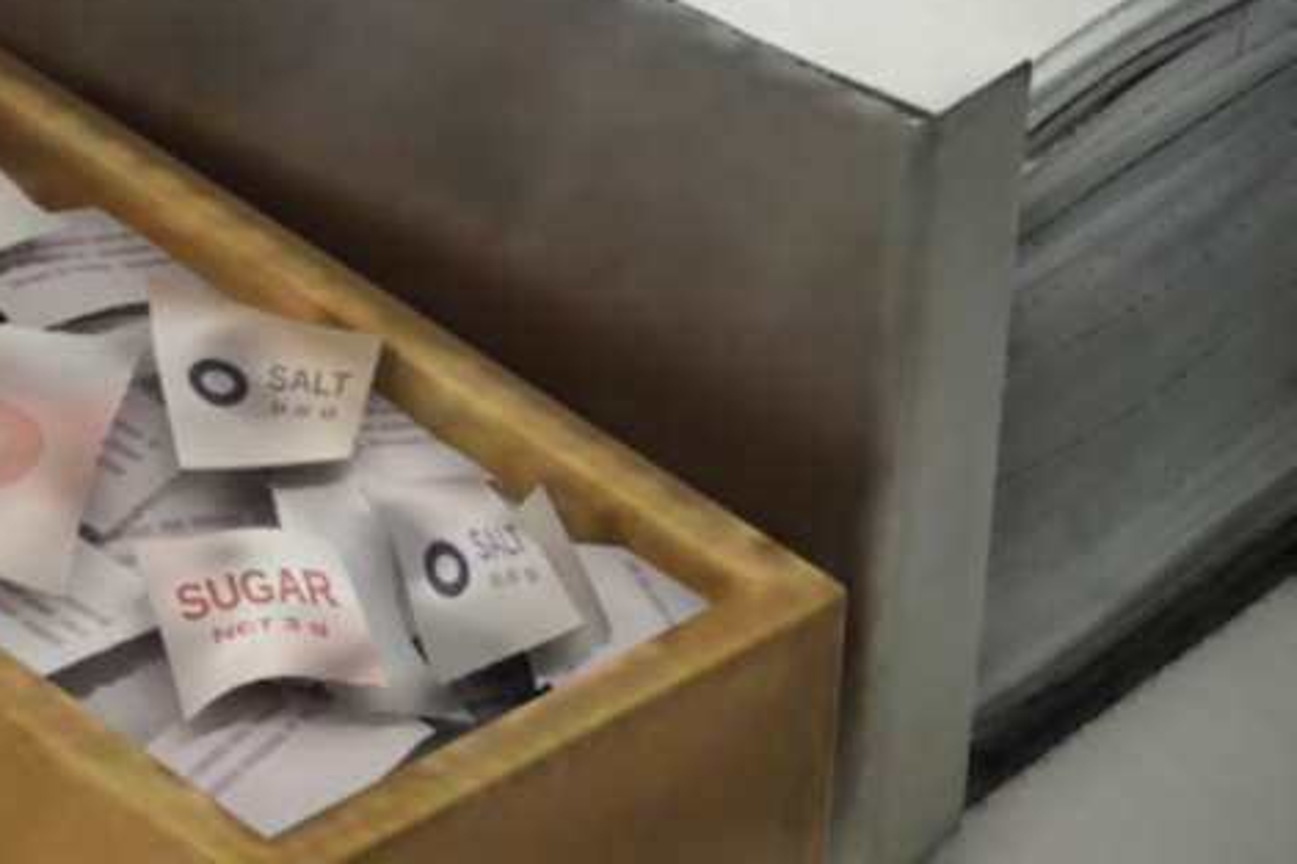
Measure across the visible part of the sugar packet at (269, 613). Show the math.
True size: about 2.3 cm
Endpoints: (160, 632), (358, 599)
Size in the image = sqrt((358 - 160)^2 + (632 - 599)^2) = 201 px
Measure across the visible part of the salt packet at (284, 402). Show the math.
True size: about 2.6 cm
Endpoints: (157, 368), (358, 422)
Size in the image = sqrt((358 - 157)^2 + (422 - 368)^2) = 208 px
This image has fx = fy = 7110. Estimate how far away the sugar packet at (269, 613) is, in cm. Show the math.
Distance = focal length * true size / size in the image = 7110 * 2.3 / 201 = 81.4 cm
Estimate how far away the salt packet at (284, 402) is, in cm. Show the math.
Distance = focal length * true size / size in the image = 7110 * 2.6 / 208 = 88.9 cm
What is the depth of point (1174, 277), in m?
0.869
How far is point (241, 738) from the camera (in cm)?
78.9
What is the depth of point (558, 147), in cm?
84.4
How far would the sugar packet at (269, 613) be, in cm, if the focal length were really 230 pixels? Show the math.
Distance = focal length * true size / size in the image = 230 * 2.3 / 201 = 2.6 cm
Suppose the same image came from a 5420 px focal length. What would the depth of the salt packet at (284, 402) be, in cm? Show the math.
Distance = focal length * true size / size in the image = 5420 * 2.6 / 208 = 67.8 cm
